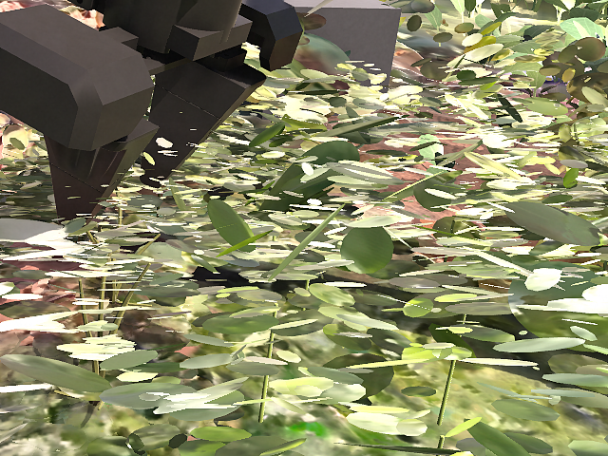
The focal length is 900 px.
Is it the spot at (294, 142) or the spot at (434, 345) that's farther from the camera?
spot at (294, 142)
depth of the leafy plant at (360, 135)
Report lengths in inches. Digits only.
19.1
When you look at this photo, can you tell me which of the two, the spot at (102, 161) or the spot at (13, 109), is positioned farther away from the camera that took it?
spot at (102, 161)
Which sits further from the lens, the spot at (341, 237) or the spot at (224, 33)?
spot at (224, 33)
